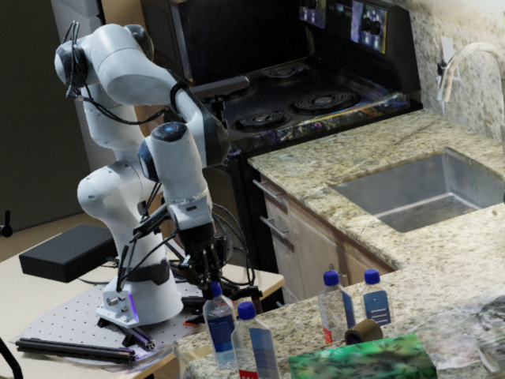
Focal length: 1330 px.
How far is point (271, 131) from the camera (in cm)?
408.8
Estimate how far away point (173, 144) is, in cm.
251.0
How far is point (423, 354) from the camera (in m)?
2.21
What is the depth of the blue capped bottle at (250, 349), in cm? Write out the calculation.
Real size: about 7.2 cm
Endpoints: (233, 352), (274, 345)
Apparent size = sqrt((274 - 233)^2 + (352 - 345)^2) = 42 px
Depth = focal length * real size / apparent size = 1330 * 7.2 / 42 = 228.0 cm
